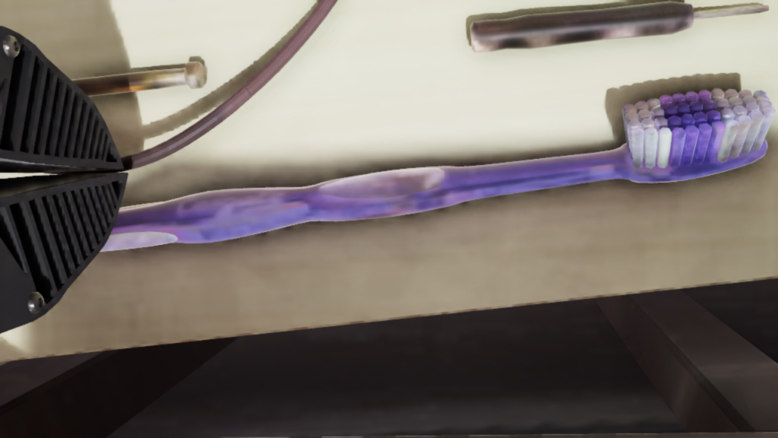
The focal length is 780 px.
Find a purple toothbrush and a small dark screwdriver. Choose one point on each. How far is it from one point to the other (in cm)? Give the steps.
Purple toothbrush: pixel (710, 144), depth ≈ 17.3 cm
Small dark screwdriver: pixel (535, 36), depth ≈ 18.3 cm
Offset in the image plane ≈ 4.5 cm
Depth offset = 18.3 - 17.3 = 1.0 cm
Total distance = √(offset in the image plane² + depth offset²) = √(4.5² + 1.0²) = 4.6 cm
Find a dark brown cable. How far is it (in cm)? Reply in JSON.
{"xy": [328, 4], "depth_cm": 19.1}
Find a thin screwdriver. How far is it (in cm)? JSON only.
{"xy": [196, 78], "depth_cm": 19.5}
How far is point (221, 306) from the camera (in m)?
0.207
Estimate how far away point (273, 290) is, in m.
0.205
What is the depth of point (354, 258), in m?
0.201
